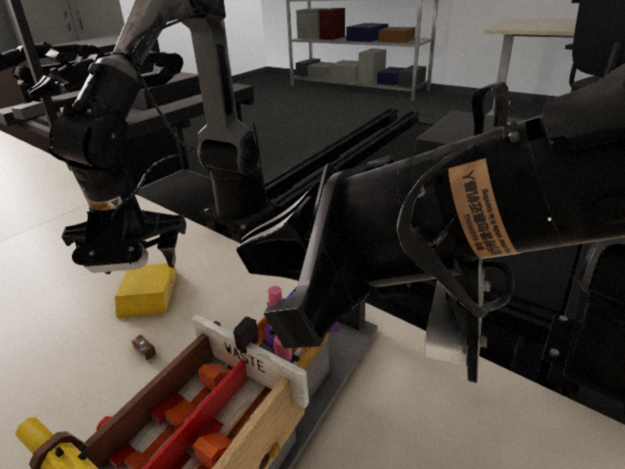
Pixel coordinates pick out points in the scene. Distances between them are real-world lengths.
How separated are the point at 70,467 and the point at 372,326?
1.245 ft

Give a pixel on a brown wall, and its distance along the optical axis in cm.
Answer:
(167, 396), 40.0 cm

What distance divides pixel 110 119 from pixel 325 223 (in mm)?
355

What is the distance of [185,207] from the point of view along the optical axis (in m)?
1.933

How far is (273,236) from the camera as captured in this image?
0.248 metres

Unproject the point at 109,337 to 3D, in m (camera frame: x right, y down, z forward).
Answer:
(-0.287, 0.139, 0.586)

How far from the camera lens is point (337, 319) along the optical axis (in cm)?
19.5

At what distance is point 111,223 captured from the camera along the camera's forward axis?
0.500 metres

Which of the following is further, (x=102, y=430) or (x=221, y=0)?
(x=221, y=0)

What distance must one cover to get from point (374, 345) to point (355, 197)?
15.59 inches

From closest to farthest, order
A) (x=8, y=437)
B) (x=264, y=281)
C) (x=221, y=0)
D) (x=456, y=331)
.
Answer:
(x=456, y=331) → (x=8, y=437) → (x=221, y=0) → (x=264, y=281)

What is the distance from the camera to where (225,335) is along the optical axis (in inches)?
16.19

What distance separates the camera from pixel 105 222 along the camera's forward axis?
1.671ft

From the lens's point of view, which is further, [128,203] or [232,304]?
[232,304]

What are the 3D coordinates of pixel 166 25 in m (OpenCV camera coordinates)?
(-0.182, -0.258, 0.476)

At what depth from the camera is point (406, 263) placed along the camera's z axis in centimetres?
21.0

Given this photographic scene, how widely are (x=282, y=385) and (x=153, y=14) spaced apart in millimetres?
441

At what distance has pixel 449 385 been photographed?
1.710 feet
